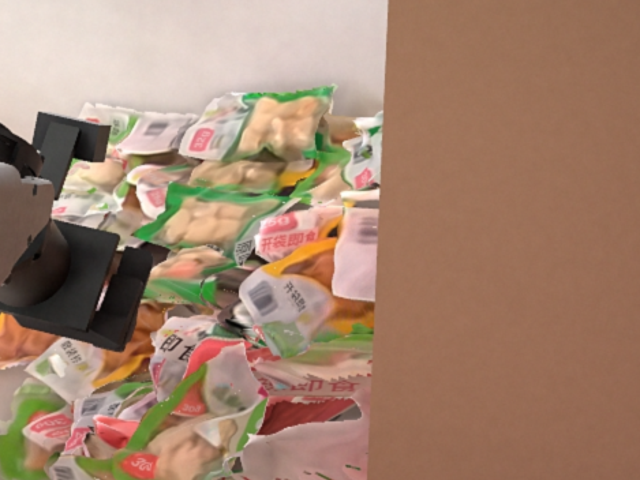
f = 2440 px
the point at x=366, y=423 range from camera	1565 mm.
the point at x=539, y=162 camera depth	933 mm.
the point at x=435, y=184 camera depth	956 mm.
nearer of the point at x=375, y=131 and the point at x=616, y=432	The point at x=616, y=432.
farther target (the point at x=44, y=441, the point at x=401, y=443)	The point at x=44, y=441.
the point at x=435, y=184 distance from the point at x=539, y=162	45 mm.
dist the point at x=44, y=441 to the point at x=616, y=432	762 mm.
